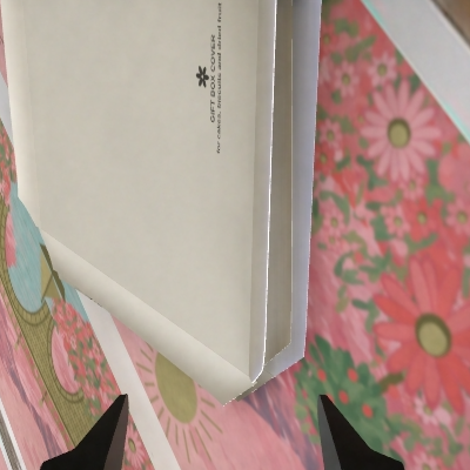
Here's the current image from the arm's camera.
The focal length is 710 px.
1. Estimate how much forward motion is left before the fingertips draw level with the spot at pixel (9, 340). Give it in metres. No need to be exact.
Looks like 0.28 metres.
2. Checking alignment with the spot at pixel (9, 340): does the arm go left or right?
I'm going with left.
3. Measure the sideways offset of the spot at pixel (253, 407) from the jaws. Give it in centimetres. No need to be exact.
I'd say 1 centimetre to the right.
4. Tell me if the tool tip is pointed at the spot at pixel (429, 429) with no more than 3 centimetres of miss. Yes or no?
no
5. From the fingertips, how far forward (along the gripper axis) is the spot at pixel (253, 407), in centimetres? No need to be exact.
Still 6 centimetres.
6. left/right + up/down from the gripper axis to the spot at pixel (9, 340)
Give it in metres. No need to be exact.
The gripper should go 0.15 metres left and 0.15 metres down.
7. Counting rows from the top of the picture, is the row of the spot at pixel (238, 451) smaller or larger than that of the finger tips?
The row number is larger for the spot at pixel (238, 451).
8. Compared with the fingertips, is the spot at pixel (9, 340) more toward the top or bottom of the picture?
The spot at pixel (9, 340) is closer to the top edge than the fingertips.
